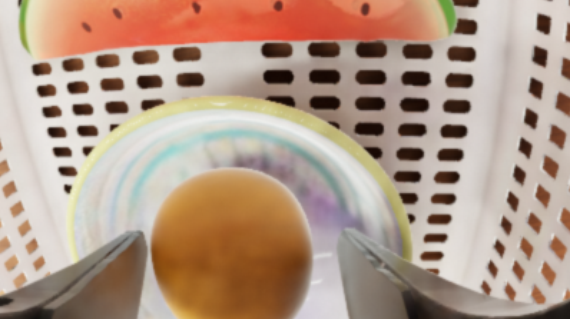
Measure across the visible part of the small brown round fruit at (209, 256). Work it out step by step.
Physical size: about 5.1 cm
Endpoints: (152, 256), (313, 256)
Size in pixels = 313 - 152 = 161 px
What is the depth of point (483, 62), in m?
0.127
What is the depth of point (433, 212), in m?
0.160
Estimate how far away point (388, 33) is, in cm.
12.1
